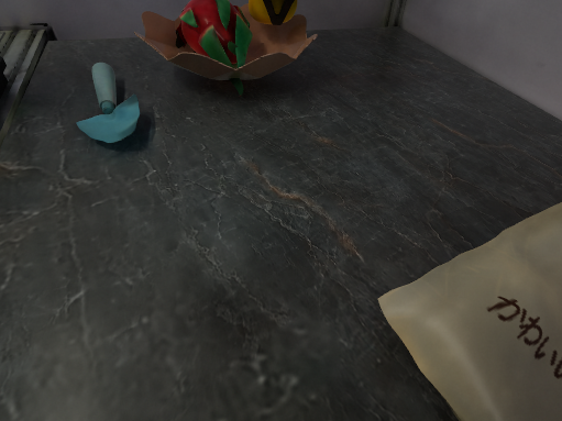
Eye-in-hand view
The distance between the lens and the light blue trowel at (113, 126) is 394 mm.
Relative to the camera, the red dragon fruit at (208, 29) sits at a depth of 474 mm.
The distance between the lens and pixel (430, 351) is 173 mm.
